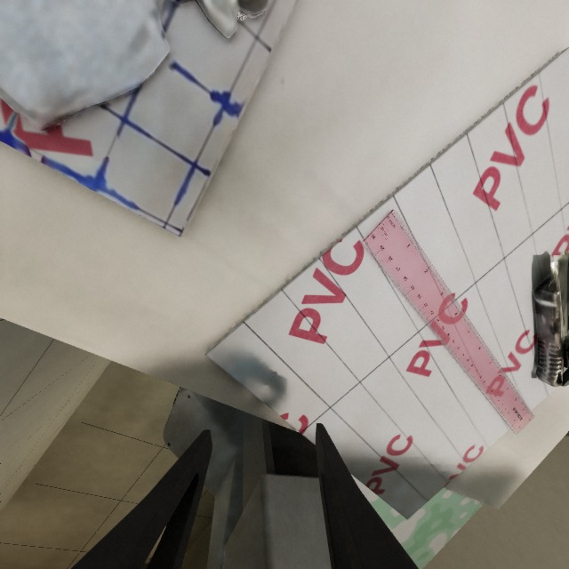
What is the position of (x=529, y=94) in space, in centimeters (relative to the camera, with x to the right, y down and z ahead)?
(15.6, -12.1, 11.4)

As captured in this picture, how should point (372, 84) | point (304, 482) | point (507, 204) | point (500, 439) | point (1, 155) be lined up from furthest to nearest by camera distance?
point (304, 482) > point (500, 439) > point (507, 204) > point (372, 84) > point (1, 155)

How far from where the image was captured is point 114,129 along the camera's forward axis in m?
0.08

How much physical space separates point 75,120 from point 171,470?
0.15 m

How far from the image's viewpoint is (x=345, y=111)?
0.10 metres

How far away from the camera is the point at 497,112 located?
112mm

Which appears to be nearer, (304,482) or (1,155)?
(1,155)

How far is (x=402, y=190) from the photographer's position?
0.11 metres

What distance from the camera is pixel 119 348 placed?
102 mm

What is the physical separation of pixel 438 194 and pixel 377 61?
8.2 cm

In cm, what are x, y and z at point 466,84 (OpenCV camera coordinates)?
(11.1, -12.2, 10.9)

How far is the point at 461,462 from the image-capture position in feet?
0.65

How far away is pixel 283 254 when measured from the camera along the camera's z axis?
109 millimetres

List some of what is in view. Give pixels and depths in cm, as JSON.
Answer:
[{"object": "small white grid board", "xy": [134, 144], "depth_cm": 7.9}, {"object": "pink plastic ruler", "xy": [436, 305], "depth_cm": 13.5}]

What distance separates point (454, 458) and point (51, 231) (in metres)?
0.38

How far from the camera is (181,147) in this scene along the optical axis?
0.272 ft

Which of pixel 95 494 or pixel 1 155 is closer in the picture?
pixel 1 155

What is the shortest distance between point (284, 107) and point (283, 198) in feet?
0.14
